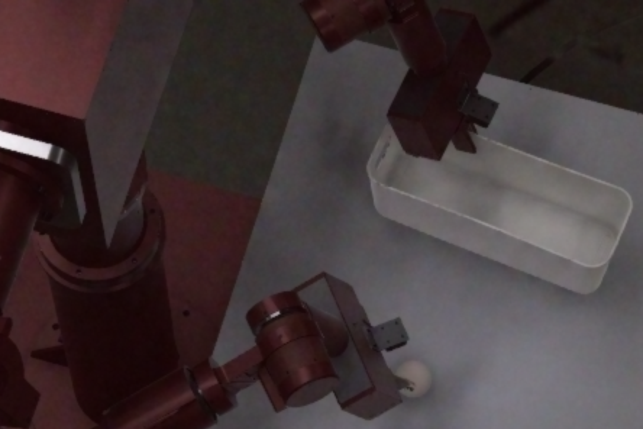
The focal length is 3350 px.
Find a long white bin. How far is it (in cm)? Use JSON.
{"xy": [498, 194], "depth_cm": 367.4}
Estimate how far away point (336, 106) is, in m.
3.771
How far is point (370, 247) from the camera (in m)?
3.704
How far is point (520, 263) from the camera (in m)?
3.617
